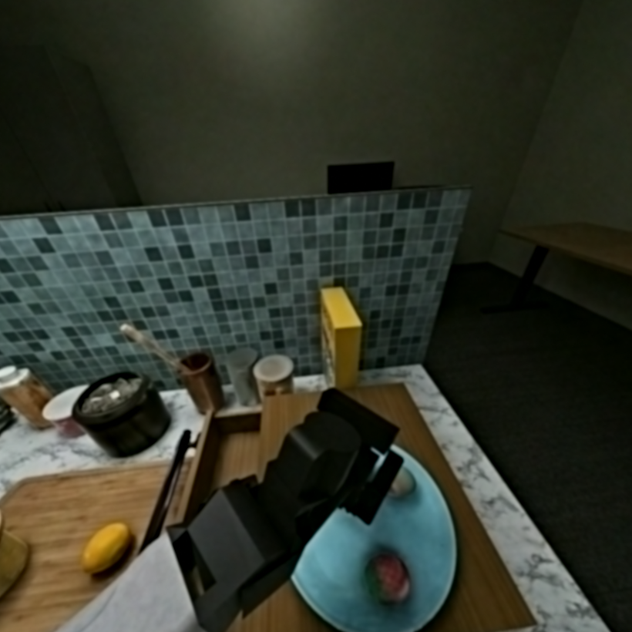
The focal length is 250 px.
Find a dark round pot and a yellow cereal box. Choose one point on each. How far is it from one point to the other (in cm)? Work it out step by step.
Dark round pot: pixel (136, 427), depth ≈ 58.7 cm
Yellow cereal box: pixel (337, 317), depth ≈ 53.6 cm
Offset in the image plane ≈ 52.5 cm
Depth offset = 58.7 - 53.6 = 5.1 cm
Distance = √(offset in the image plane² + depth offset²) = √(52.5² + 5.1²) = 52.7 cm
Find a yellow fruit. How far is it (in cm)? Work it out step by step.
Pixel: (108, 552)
Opposite edges: (93, 537), (117, 561)
Span in the image = √((117 - 93)² + (561 - 537)²) = 34 px
True span ≈ 5.6 cm
Depth = focal length · true span / span in the image = 250 · 5.6 / 34 = 41.2 cm
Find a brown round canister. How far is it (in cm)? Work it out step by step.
Pixel: (208, 385)
Opposite edges: (189, 354), (218, 411)
Span in the image = √((218 - 189)² + (411 - 354)²) = 64 px
True span ≈ 17.7 cm
Depth = focal length · true span / span in the image = 250 · 17.7 / 64 = 69.1 cm
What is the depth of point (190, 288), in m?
0.624
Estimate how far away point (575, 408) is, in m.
1.491
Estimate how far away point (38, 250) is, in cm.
54.1
